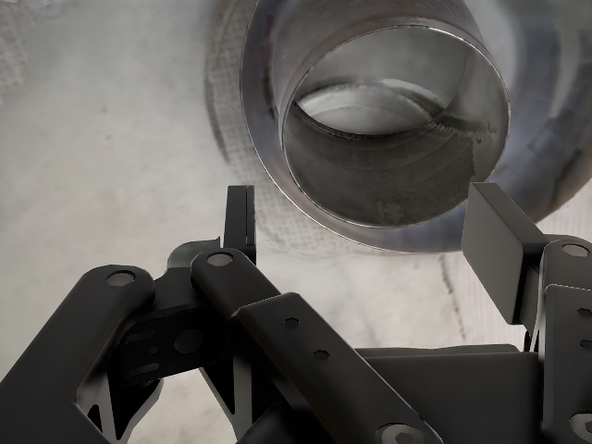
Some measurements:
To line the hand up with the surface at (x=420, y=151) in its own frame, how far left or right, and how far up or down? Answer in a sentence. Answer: To center the surface at (x=420, y=151) on the tool axis, the gripper moves 8.2 cm to the right and 7.1 cm down.
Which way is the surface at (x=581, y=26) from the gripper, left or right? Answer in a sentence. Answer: In the photo, the surface at (x=581, y=26) is found to the right of the gripper.
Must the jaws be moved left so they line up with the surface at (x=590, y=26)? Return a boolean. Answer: False
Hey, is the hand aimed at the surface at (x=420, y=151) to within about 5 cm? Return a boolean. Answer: False
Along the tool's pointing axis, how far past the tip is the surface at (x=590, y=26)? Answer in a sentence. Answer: The forward distance from the fingertips along the tool axis to the surface at (x=590, y=26) is 24.0 cm.
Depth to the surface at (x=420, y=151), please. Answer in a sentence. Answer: The surface at (x=420, y=151) is at a depth of 42.2 cm.
